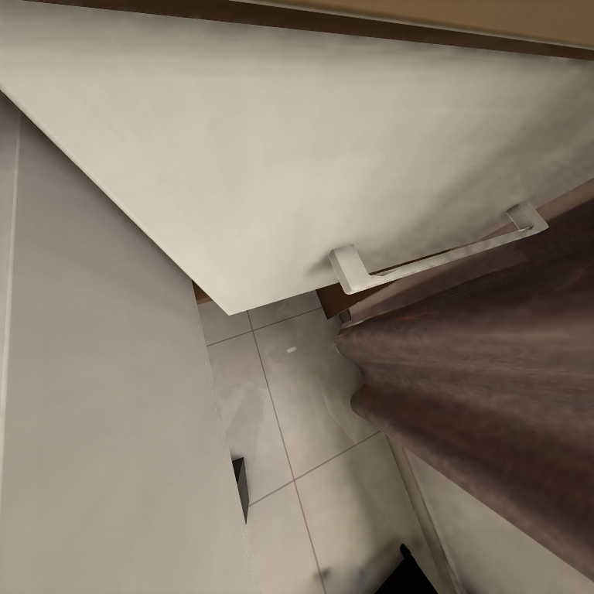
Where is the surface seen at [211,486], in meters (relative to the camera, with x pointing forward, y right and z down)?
(0.094, -0.046, 0.102)

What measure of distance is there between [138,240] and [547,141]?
0.219 m

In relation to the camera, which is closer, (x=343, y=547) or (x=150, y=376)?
(x=150, y=376)

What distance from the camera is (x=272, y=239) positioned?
8.4cm

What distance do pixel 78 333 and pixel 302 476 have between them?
97.5 cm

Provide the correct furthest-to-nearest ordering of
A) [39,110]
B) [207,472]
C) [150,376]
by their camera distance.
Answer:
[207,472] > [150,376] > [39,110]

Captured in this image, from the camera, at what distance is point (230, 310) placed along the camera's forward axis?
16.5 centimetres

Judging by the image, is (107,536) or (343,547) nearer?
(107,536)

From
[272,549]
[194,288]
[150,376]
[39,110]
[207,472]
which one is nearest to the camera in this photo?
[39,110]

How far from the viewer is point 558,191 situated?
0.578 ft

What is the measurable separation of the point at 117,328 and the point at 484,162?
17.7 cm

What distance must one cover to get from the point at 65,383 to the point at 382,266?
0.241 meters

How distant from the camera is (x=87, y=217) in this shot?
66 millimetres

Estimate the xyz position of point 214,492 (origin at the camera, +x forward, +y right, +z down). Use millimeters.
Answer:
(96, -45, 107)

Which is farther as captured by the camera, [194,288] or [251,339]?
[251,339]

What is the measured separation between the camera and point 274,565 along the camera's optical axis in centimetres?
62.2

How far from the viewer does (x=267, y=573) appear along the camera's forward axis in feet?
2.012

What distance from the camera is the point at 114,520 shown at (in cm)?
4.5

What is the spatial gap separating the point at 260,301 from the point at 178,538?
13.6cm

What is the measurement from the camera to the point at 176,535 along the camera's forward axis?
0.204ft

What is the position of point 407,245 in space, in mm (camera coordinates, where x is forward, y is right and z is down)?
(169, 106, -50)

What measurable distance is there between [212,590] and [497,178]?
25.0 cm

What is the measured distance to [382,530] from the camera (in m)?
0.697
